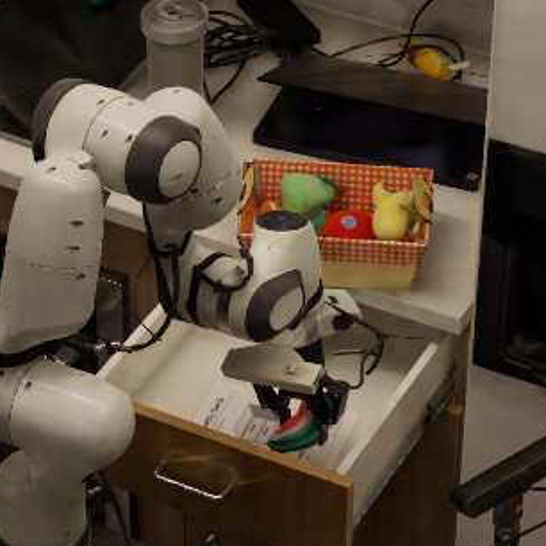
The range from the camera to the green fruit plush at (295, 200) is 3.73 m.
The straight-line distance between the green fruit plush at (295, 200) and the watermelon at (282, 439) is 0.37 m.
Point (127, 84) appears at a camera distance of 4.10 m.
Of the watermelon at (282, 439) and point (195, 159), the one sitting further away is the watermelon at (282, 439).
Point (115, 409) appears at a camera distance of 3.07 m.
